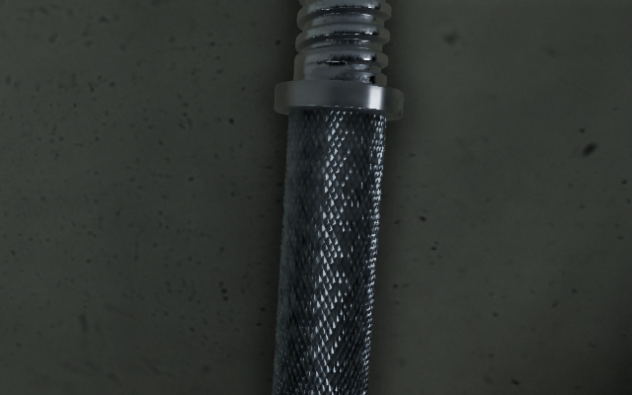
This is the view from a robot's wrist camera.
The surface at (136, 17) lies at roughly 174 mm from the camera.
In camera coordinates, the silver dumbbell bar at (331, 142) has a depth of 139 mm.
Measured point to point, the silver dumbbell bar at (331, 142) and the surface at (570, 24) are 79 mm apart.
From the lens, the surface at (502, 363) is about 166 mm away.
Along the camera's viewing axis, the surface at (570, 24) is 160 mm out.
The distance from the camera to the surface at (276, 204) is 171 mm.
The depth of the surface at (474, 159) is 165 mm.
